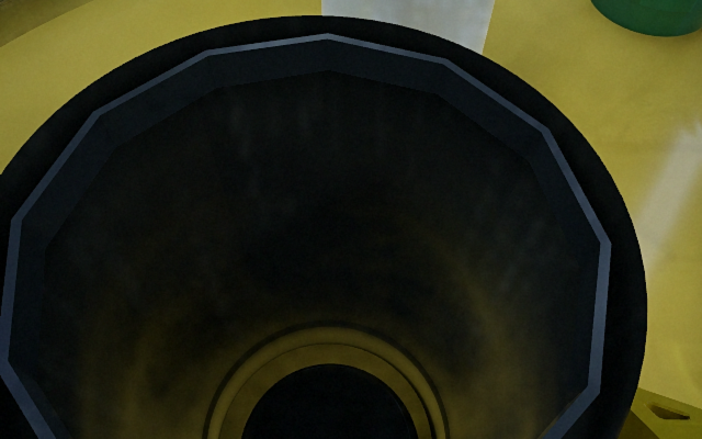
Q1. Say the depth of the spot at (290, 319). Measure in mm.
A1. Depth: 187 mm.

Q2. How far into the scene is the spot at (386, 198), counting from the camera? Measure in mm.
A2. The camera is 138 mm from the spot at (386, 198).

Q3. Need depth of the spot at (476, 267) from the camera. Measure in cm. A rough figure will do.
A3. Approximately 13 cm.

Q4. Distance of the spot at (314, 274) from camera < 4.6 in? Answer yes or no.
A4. No.

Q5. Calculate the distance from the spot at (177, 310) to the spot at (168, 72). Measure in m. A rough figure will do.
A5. Around 0.07 m, point to point.

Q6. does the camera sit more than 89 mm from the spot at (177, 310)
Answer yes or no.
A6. Yes.

